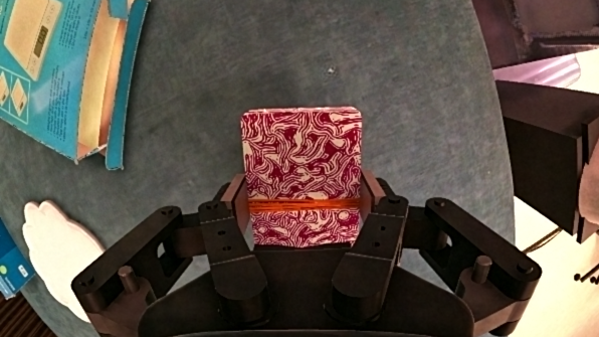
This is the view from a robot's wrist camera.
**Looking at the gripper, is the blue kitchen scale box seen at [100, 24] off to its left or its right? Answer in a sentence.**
Relative to the end effector, the blue kitchen scale box seen at [100, 24] falls on the left.

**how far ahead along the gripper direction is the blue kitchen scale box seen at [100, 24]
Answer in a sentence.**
The along-axis distance from the fingertips to the blue kitchen scale box seen at [100, 24] works out to 51 mm.

